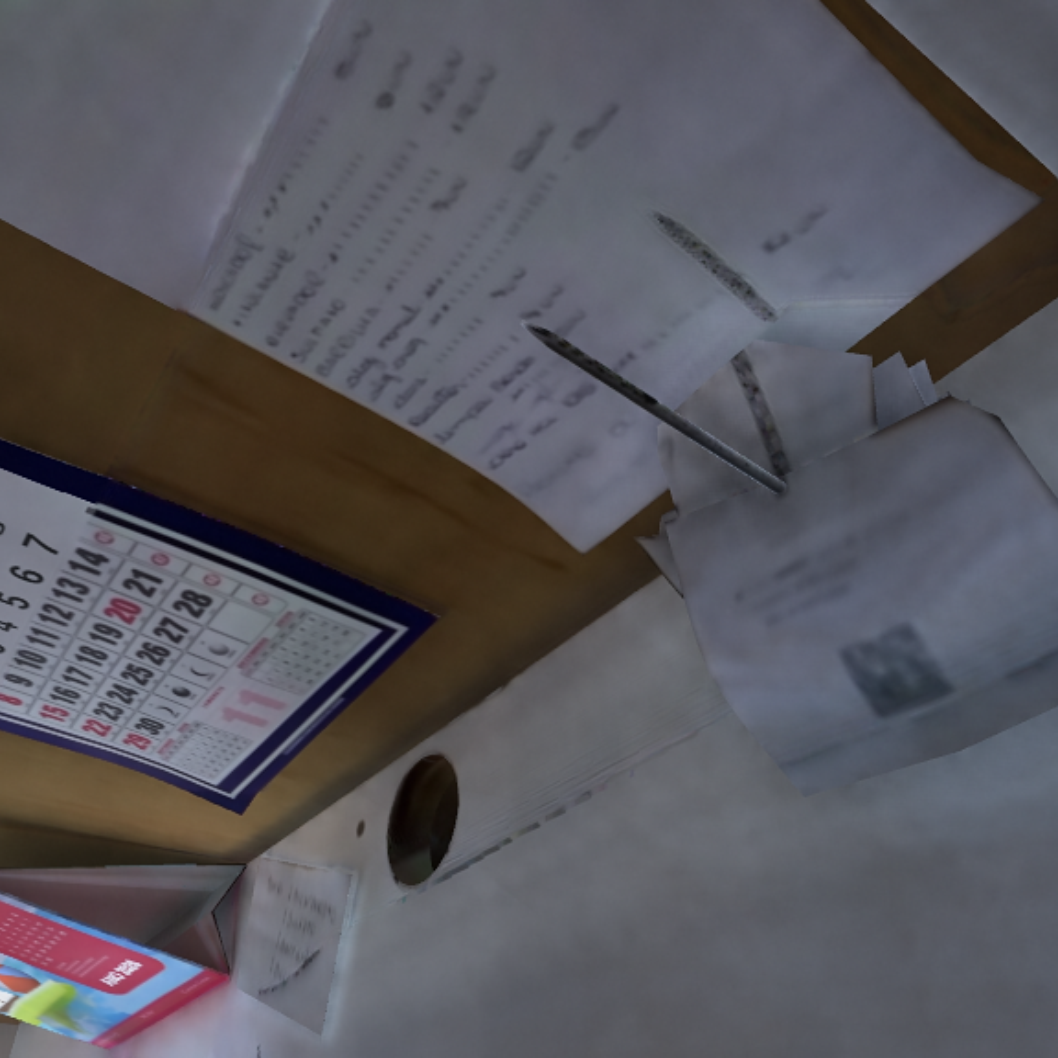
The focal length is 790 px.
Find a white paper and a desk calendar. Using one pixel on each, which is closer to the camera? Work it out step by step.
White paper: pixel (906, 551), depth ≈ 15.2 cm
Desk calendar: pixel (135, 956), depth ≈ 45.4 cm
Compare the depths: 15.2 < 45.4
Closer: white paper
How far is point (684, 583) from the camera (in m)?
0.192
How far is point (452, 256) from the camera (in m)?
0.191
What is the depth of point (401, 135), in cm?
16.9
